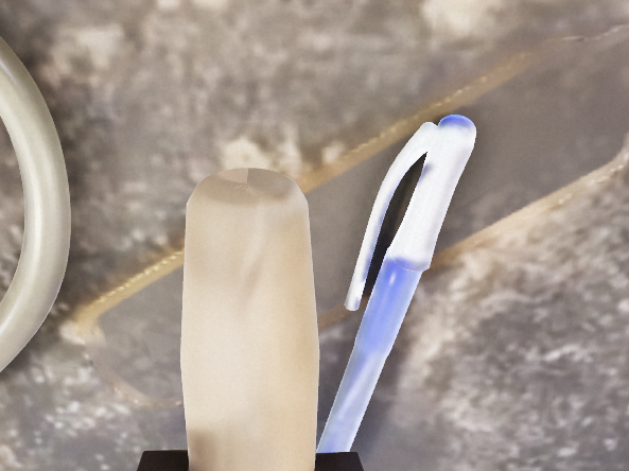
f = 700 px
(1) Camera-to-point [562, 16] range?
Solution: approx. 0.134 m
(2) What is the true 3D distance from the blue ballpoint pen at [355, 384] to point [221, 465]?
Solution: approx. 0.072 m
(3) Farther one, point [221, 465] or point [589, 159]?
Solution: point [589, 159]
(4) Which of point [379, 306] or point [608, 352] is the shorter distance from the camera?
Solution: point [379, 306]
(5) Taking 0.07 m as the threshold, is the blue ballpoint pen at [355, 384] beyond it from the camera? Write 1 for yes and 0 for no.
Solution: 1
